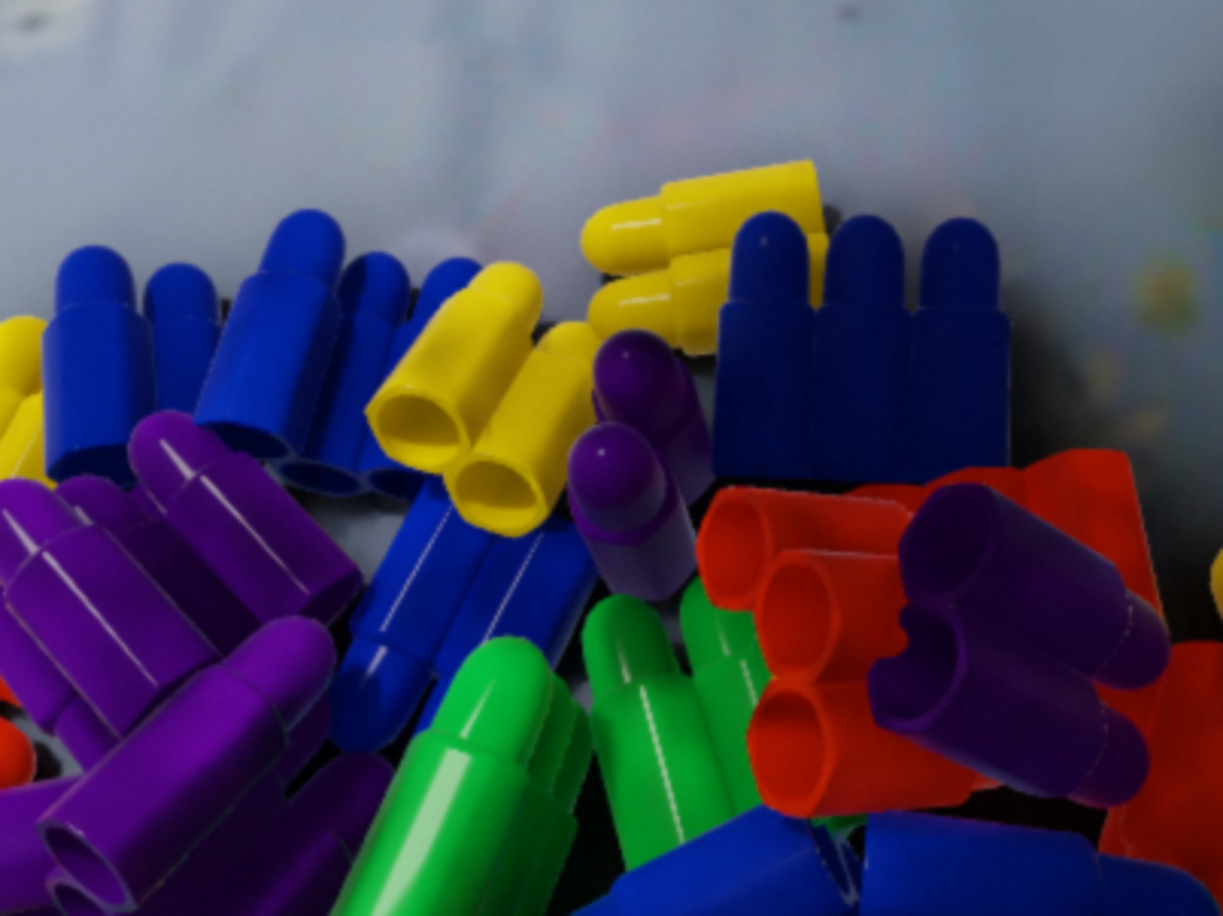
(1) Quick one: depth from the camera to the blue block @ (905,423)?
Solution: ~211 mm.
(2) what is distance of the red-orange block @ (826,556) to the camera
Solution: ~166 mm.
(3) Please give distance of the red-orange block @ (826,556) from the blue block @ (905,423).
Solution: ~48 mm.
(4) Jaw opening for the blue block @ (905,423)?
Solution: ~42 mm.
